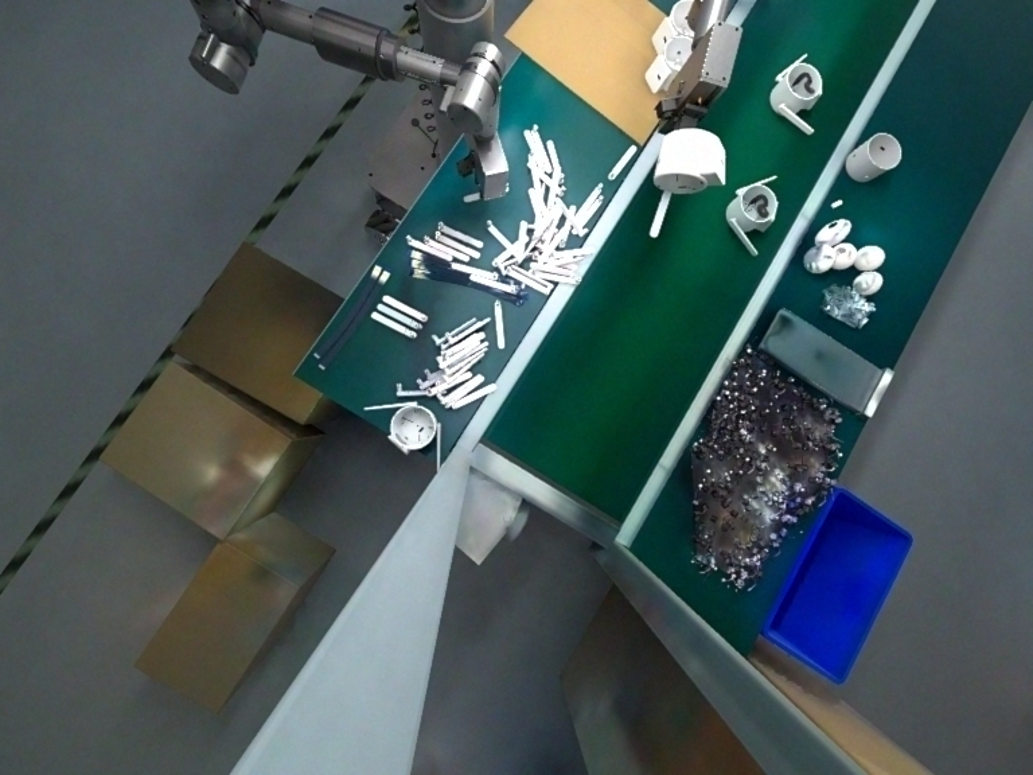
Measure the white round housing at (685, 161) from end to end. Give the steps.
True size ≈ 9.7 cm
Endpoints: (658, 161), (724, 161)
Apparent size = 724 - 658 = 66 px
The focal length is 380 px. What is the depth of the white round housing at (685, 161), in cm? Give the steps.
Depth = focal length · true size / apparent size = 380 · 9.7 / 66 = 55.8 cm
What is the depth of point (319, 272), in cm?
152.5
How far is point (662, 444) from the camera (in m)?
0.887
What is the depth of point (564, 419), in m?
0.869
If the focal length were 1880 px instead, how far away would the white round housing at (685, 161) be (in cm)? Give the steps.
Depth = focal length · true size / apparent size = 1880 · 9.7 / 66 = 276.3 cm
